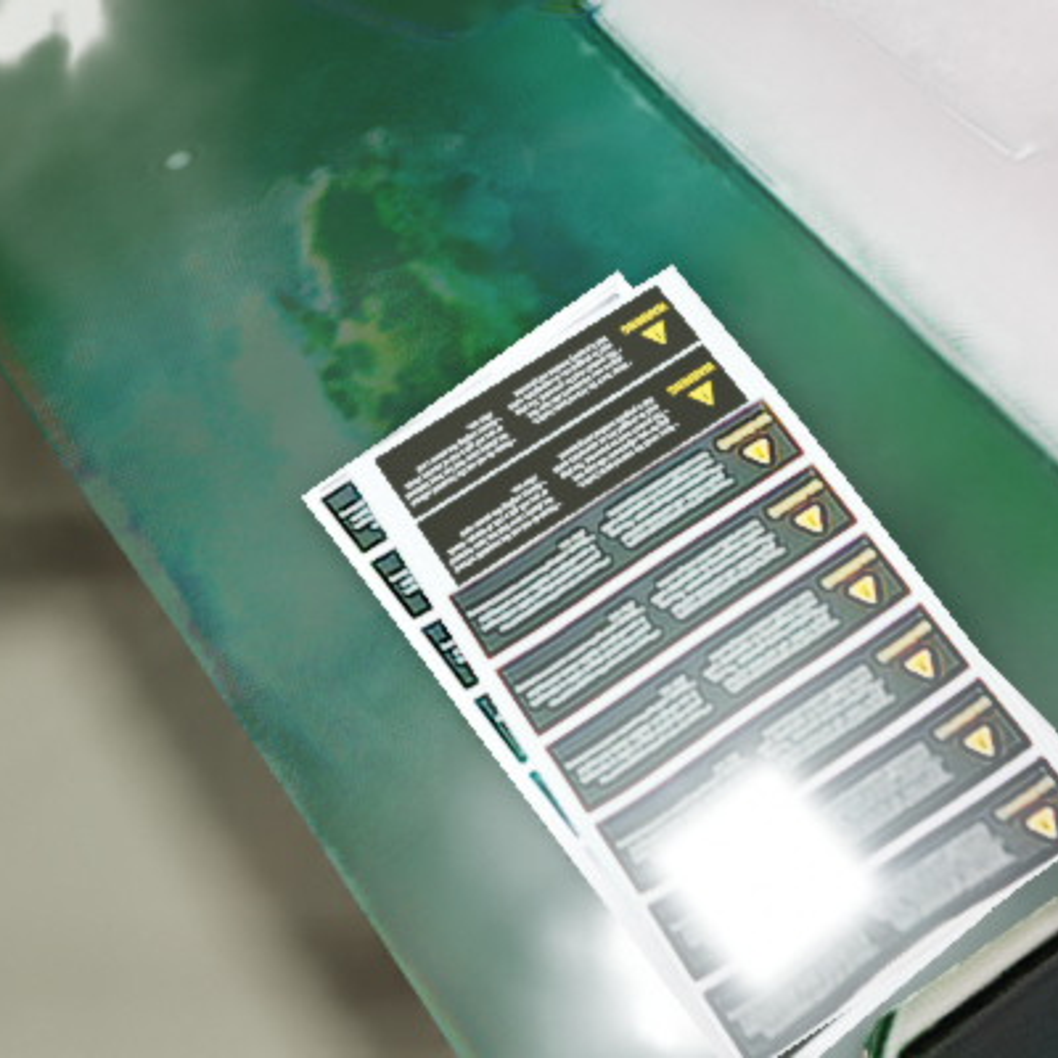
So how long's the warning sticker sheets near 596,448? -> 11.0 cm.
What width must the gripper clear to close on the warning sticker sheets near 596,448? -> 2.5 cm.
